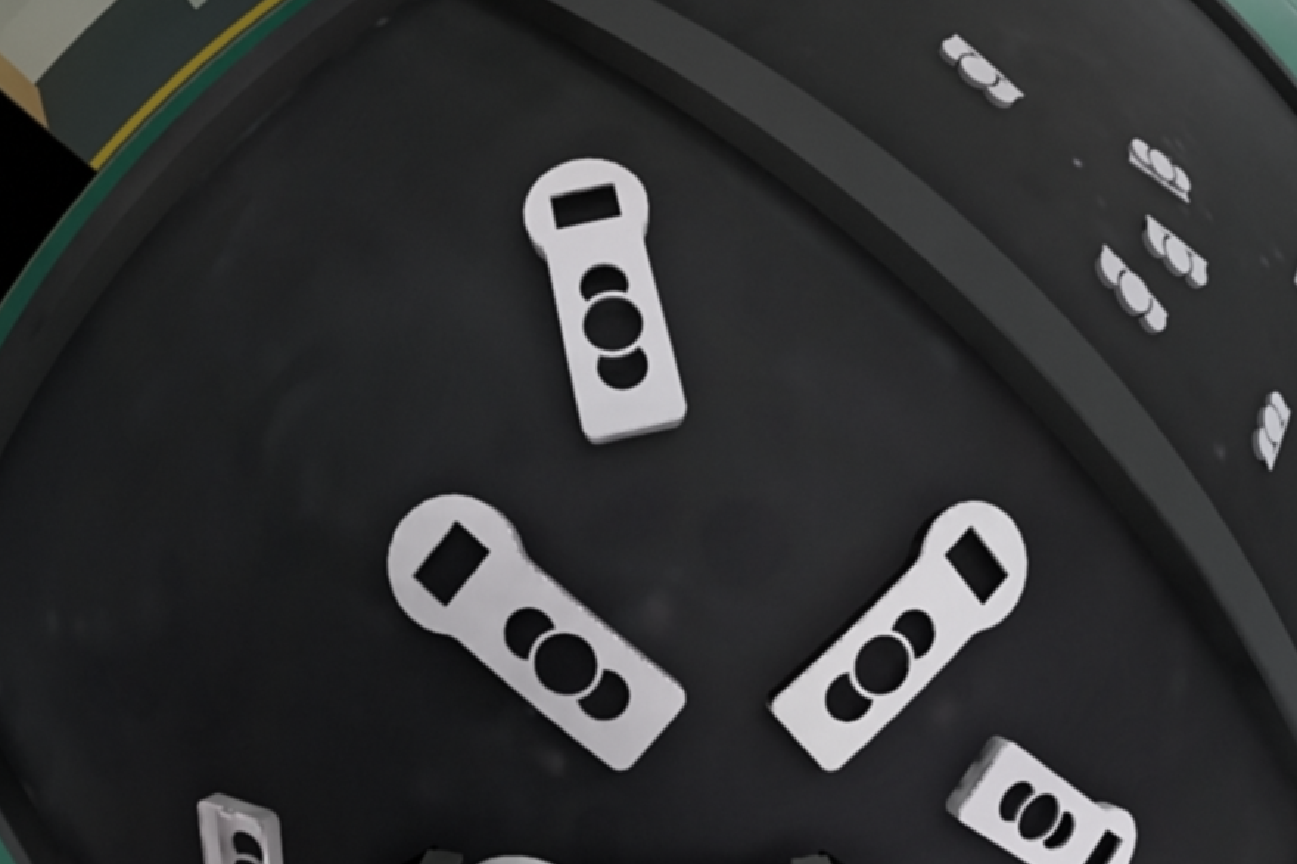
Prompt: Any idea how wide the white perforated slab near x=615, y=407 is?
1) 18 millimeters
2) 31 millimeters
Response: 1)

Prompt: Estimate the distance from the camera to the small white triple disc near x=1274, y=401.
1) 114 millimeters
2) 71 millimeters
3) 186 millimeters
4) 43 millimeters
Response: 1)

Prompt: Please report the distance between the lens and the white perforated slab near x=615, y=407.
1) 208 millimeters
2) 107 millimeters
Response: 2)

